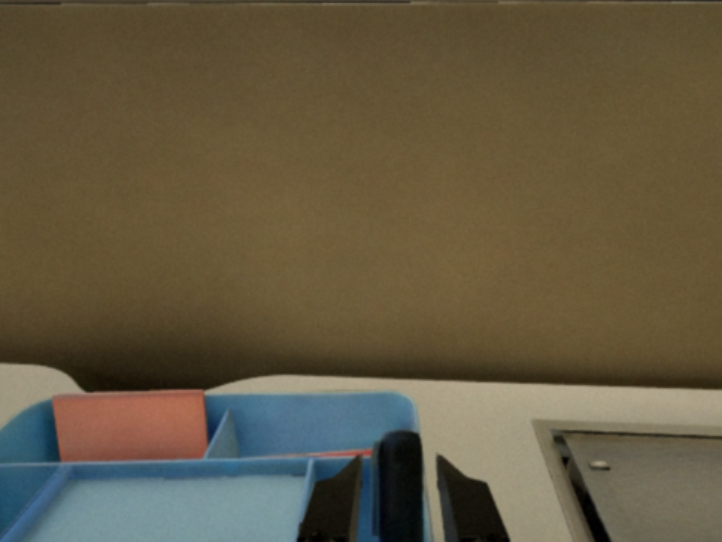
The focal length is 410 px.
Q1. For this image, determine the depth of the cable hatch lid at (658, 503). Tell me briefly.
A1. From the lens, the cable hatch lid at (658, 503) is about 248 millimeters away.

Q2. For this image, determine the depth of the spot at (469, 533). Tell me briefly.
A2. From the lens, the spot at (469, 533) is about 98 millimeters away.

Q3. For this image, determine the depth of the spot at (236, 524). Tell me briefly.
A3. From the lens, the spot at (236, 524) is about 159 millimeters away.

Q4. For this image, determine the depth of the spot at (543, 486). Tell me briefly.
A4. From the lens, the spot at (543, 486) is about 268 millimeters away.

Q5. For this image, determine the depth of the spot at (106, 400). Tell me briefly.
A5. From the lens, the spot at (106, 400) is about 220 millimeters away.

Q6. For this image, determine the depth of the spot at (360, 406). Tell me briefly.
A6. From the lens, the spot at (360, 406) is about 219 millimeters away.

